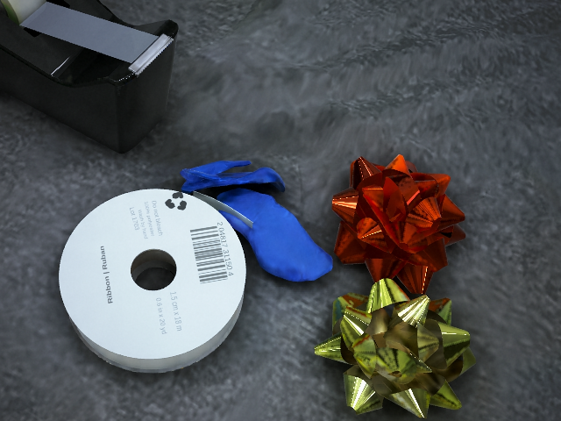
What is the distance between the camera and the gold bow near <398, 372>?
[A] 50.0 centimeters
[B] 35.4 centimeters
Answer: B
How far away does the white ribbon spool near <97, 247> sit from the point where this was shot?
[A] 8.8 centimeters
[B] 72.2 centimeters
[C] 17.7 centimeters
[D] 35.8 centimeters
Answer: D
If I drew a straight line from the gold bow near <398, 372> to the red bow near <396, 239>, how long would it be?
[A] 4.0 centimeters
[B] 8.9 centimeters
[C] 5.9 centimeters
Answer: C
How far into the scene is the red bow near <396, 239>, counting from the camera?
[A] 3.9 centimeters
[B] 36.6 centimeters
[C] 17.4 centimeters
[D] 8.2 centimeters
Answer: B
